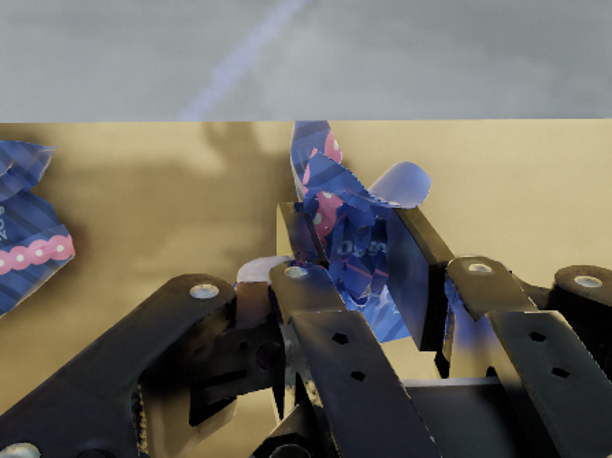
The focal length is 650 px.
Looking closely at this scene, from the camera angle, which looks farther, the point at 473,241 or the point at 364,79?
the point at 473,241

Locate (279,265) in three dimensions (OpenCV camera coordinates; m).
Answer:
(-0.005, 0.007, 0.129)

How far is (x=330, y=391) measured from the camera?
3.36 inches

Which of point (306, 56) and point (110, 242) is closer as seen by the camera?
point (306, 56)

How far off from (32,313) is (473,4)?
175 mm

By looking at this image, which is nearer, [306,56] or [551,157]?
[306,56]

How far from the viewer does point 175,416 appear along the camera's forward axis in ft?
0.355

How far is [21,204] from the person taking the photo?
0.172 meters

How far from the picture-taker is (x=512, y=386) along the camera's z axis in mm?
97

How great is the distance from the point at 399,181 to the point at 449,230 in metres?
0.047

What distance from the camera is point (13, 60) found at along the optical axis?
0.044 metres

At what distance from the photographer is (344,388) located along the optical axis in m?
0.087

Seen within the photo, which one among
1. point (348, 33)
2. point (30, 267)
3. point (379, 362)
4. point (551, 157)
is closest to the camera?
point (348, 33)

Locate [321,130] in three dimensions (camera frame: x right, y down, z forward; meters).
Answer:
(0.003, -0.023, 0.152)

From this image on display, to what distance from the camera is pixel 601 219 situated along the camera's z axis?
0.205 meters

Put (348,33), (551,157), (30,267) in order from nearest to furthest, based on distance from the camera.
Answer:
(348,33) < (30,267) < (551,157)

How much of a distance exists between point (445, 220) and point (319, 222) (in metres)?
0.054

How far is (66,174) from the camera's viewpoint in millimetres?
174

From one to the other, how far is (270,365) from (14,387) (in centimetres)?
11.4

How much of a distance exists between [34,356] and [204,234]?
0.218ft

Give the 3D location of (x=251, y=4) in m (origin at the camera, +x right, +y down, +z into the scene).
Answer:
(-0.004, -0.016, 0.046)

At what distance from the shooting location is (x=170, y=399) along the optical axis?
0.105 m

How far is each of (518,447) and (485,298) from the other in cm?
3.5
